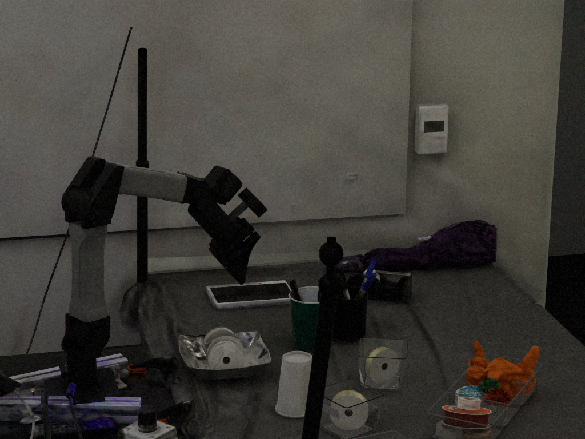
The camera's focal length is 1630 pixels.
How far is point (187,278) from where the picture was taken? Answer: 4.00m
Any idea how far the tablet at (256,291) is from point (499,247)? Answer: 0.72m
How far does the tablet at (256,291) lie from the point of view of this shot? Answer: 3.88m
